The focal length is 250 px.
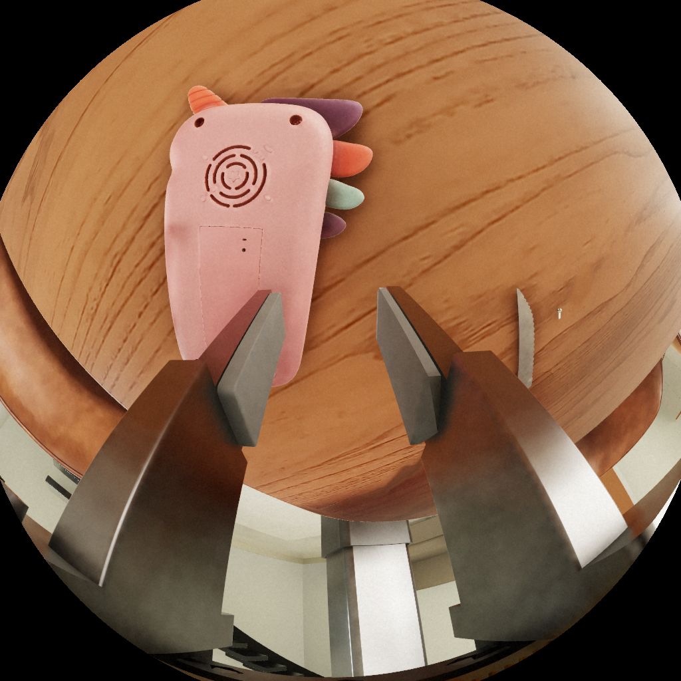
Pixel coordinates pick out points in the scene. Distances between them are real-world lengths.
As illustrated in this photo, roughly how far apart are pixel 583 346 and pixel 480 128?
0.200 metres

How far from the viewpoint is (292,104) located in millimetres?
63

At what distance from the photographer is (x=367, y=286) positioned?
0.121m

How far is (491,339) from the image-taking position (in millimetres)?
142

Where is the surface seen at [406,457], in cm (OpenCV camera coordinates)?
(5.8, 10.3, 20.2)

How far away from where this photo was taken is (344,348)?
139 millimetres

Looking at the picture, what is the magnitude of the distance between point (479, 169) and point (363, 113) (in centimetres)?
6.1

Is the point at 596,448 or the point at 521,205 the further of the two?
the point at 596,448

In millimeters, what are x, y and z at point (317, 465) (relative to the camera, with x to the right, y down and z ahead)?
(-20, 108, 200)

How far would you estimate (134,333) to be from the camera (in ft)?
0.412

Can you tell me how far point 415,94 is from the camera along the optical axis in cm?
7.2

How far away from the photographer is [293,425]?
171 millimetres

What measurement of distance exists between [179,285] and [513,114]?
18.4 centimetres

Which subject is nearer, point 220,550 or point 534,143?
point 220,550

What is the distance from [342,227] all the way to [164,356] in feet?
0.439

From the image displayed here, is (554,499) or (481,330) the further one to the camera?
(481,330)

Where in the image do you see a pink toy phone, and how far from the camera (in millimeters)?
(234, 158), 67 millimeters

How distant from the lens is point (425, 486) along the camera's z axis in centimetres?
24.1
